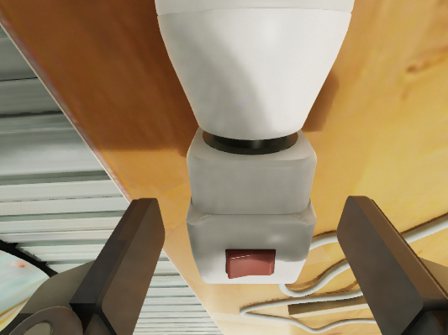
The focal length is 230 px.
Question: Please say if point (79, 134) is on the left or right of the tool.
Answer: Left.

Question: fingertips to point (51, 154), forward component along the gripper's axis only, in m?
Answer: 0.053 meters.

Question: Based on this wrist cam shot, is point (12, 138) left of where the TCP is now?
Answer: Yes.

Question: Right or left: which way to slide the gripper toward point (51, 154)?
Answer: Left.

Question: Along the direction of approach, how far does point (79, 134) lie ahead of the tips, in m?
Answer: 0.046 meters.

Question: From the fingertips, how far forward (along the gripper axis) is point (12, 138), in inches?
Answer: 2.0 inches.

